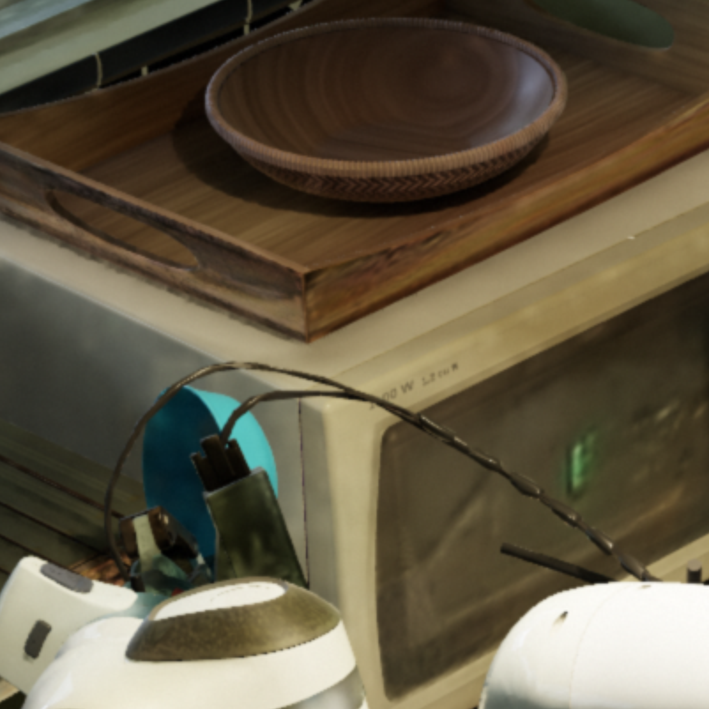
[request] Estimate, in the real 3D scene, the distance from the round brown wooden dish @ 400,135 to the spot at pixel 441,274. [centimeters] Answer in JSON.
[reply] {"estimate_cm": 20}
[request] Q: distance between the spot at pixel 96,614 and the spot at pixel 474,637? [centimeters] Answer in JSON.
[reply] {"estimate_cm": 60}
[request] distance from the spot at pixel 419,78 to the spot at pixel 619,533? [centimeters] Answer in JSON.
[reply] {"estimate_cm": 37}
